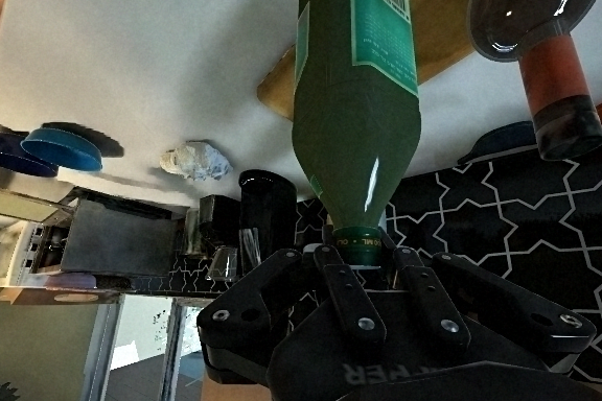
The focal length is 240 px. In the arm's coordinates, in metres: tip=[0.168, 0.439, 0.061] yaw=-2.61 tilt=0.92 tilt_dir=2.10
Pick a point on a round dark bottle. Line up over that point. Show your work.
Round dark bottle: at (496, 18)
Going straight down, the gripper lands at: (349, 215)
Error right in the image ≈ 0.122 m
Error up in the image ≈ 0.024 m
Image right, in the arm's axes = (cos(yaw), sin(yaw)) = (cos(-2.61), sin(-2.61)) = (-0.862, -0.507)
Image up, in the arm's axes = (-sin(yaw), cos(yaw)) = (0.507, -0.862)
Move = error right × image right + error up × image up = 0.122 × (-0.862, -0.507) + 0.024 × (0.507, -0.862) = (-0.093, -0.083) m
Goal = tip + move = (0.168, 0.439) + (-0.093, -0.083) = (0.075, 0.356) m
Length of the move = √((-0.093)² + (-0.083)²) = 0.125 m
Lined up before moving (within 0.02 m)? 0.125 ≥ 0.02, so no
